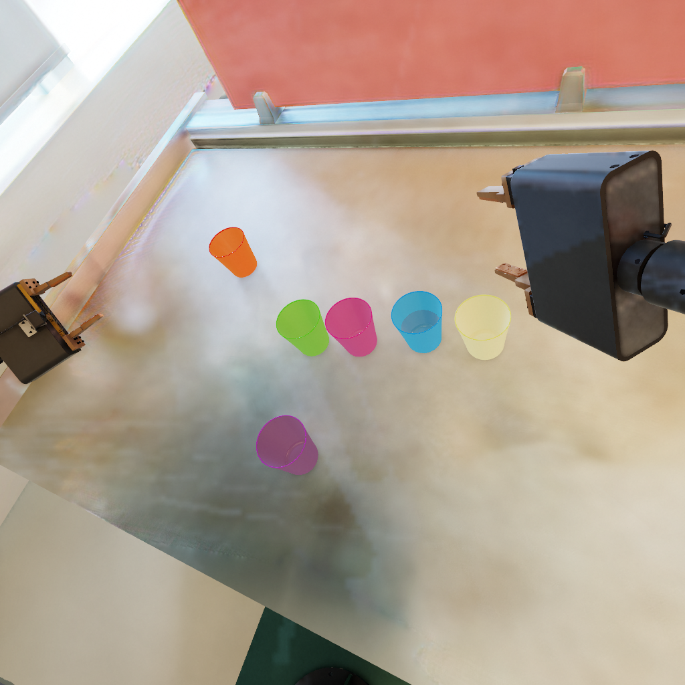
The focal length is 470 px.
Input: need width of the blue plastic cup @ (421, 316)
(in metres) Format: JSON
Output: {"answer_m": 0.076}
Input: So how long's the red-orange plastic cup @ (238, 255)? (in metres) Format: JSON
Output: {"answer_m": 0.104}
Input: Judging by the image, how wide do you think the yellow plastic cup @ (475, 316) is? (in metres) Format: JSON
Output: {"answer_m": 0.078}
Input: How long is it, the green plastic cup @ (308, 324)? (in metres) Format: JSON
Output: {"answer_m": 0.101}
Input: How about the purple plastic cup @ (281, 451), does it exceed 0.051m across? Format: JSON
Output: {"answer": true}
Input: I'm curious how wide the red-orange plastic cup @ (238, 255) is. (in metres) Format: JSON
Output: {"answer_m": 0.069}
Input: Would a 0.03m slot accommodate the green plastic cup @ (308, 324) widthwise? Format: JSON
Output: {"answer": false}
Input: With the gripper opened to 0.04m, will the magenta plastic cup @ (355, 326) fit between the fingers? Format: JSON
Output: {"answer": false}
